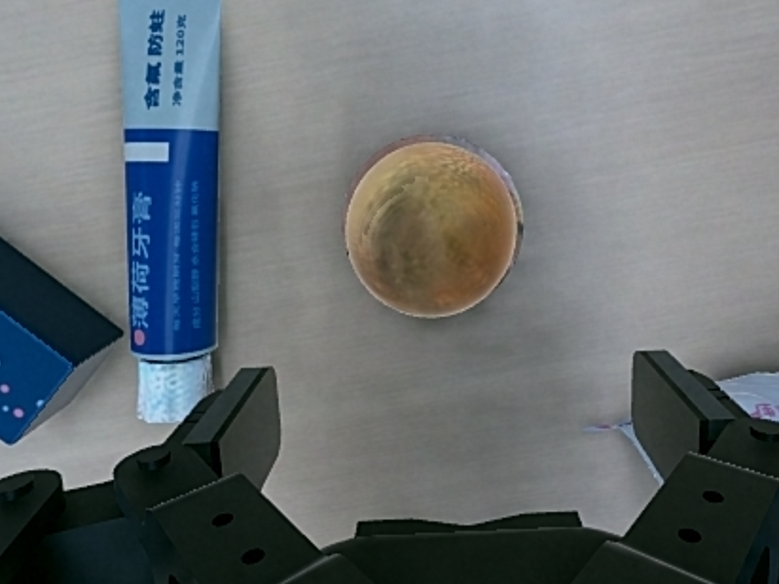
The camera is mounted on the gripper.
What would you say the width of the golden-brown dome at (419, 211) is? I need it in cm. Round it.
8 centimeters
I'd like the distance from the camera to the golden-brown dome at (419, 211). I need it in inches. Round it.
9 inches
